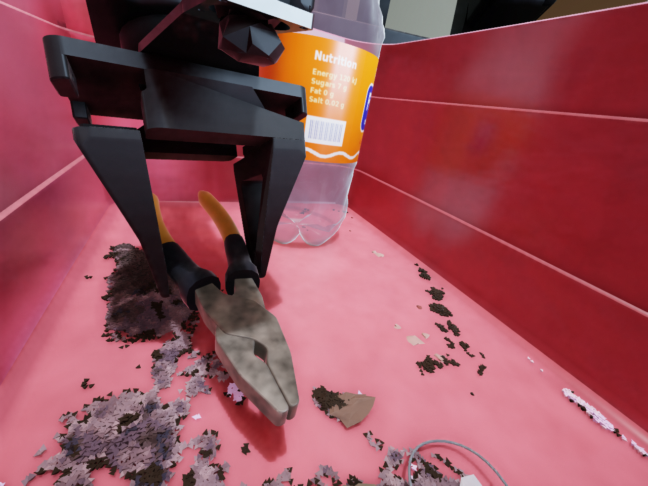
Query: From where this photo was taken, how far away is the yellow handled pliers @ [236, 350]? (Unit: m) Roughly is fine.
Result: About 0.11 metres
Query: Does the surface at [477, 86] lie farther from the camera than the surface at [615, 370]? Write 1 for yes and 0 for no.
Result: 1
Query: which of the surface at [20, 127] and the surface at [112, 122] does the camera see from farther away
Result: The surface at [112, 122]
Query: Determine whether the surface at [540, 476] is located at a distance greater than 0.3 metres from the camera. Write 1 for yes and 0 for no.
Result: 0
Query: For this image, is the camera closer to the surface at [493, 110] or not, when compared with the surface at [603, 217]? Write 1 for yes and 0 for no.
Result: 0
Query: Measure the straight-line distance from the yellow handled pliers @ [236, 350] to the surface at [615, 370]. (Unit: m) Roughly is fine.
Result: About 0.21 metres
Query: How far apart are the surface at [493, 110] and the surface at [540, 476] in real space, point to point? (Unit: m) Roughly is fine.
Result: About 0.24 metres
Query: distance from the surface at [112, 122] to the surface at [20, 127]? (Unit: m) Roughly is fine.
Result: About 0.14 metres
